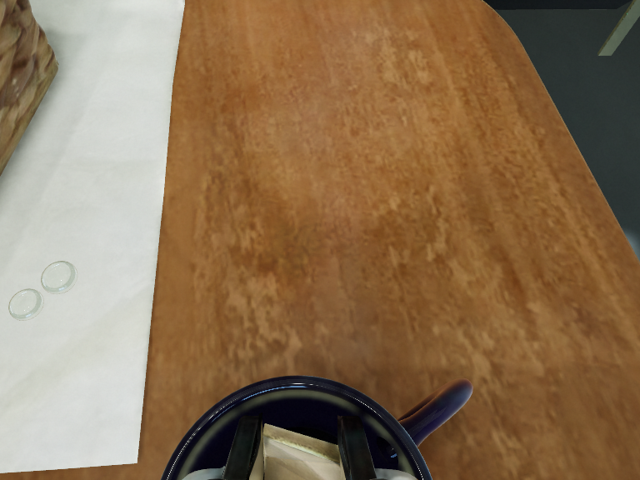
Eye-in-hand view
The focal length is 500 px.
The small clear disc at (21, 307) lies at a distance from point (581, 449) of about 11 inches.
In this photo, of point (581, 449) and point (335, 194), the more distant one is point (335, 194).
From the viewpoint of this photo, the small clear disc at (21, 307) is 10 inches away.
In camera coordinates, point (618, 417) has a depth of 10 inches.
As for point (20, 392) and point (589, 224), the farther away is point (589, 224).
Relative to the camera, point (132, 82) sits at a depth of 13 inches.
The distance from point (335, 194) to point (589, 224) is 6 inches.
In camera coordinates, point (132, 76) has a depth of 14 inches.
